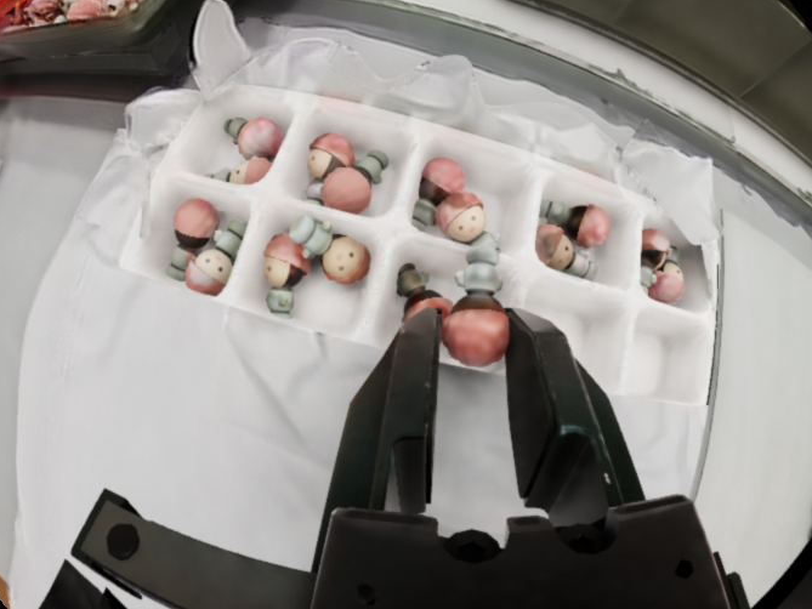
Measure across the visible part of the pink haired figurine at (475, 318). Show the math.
Actual size ≈ 3.3 cm
Edges: (475, 246), (475, 367)
Apparent size = 367 - 246 = 121 px
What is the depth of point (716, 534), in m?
0.141
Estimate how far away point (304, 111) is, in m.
0.125
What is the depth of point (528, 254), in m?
0.127
